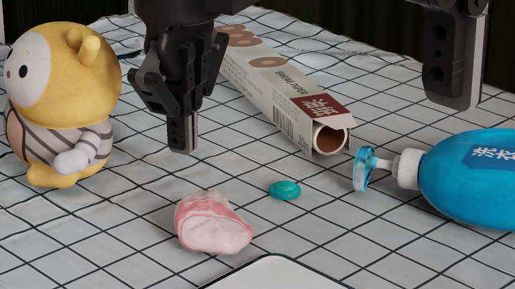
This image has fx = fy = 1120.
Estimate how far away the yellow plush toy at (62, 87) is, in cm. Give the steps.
Real size ≈ 14.9 cm
Edge pixels: (61, 188), (63, 21)
Size in pixels = √((63 - 61)² + (188 - 21)²) = 167 px
Distance from the camera = focal length · real size / size in pixels = 1120 · 14.9 / 167 = 99.9 cm
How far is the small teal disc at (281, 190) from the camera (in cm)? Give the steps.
Real size ≈ 3.0 cm
Edge pixels: (268, 190), (301, 190)
Size in pixels = 301 - 268 = 33 px
Distance from the camera = focal length · real size / size in pixels = 1120 · 3.0 / 33 = 101.8 cm
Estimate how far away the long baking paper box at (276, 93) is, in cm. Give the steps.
Real size ≈ 5.8 cm
Edge pixels: (262, 112), (297, 69)
Size in pixels = √((297 - 262)² + (112 - 69)²) = 55 px
Distance from the camera = focal length · real size / size in pixels = 1120 · 5.8 / 55 = 118.1 cm
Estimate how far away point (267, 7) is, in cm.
158.1
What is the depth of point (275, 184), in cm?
101.3
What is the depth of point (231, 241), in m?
0.906
